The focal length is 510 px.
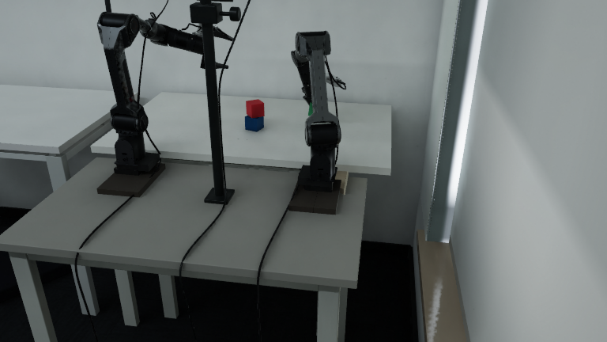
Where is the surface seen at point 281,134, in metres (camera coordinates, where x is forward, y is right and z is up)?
(1.820, -0.077, 0.128)

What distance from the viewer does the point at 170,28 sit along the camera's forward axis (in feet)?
5.46

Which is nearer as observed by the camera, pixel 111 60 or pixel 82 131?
pixel 111 60

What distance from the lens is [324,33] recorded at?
1.50 meters

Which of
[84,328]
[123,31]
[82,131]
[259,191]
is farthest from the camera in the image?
[84,328]

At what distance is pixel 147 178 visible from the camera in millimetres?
1556

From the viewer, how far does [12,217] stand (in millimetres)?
2691

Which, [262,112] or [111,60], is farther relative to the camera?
[262,112]

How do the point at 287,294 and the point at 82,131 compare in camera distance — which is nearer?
the point at 82,131

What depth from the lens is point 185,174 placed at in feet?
5.32

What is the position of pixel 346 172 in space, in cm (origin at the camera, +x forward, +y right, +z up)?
(160.9, 13.5, -0.4)

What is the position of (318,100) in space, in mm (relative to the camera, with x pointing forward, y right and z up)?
(1445, 41, 200)

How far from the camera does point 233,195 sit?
150.1cm

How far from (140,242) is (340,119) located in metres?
0.96

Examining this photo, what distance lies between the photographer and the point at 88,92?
2229mm

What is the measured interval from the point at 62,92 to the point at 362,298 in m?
1.56

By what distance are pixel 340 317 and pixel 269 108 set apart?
85.1cm

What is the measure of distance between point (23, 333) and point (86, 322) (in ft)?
0.74

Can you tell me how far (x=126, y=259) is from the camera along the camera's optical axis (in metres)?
1.24

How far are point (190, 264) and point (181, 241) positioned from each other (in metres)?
0.10

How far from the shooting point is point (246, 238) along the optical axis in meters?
1.30

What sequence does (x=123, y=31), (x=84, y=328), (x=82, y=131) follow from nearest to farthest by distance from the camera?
(x=123, y=31) → (x=82, y=131) → (x=84, y=328)

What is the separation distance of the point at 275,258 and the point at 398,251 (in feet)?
4.28
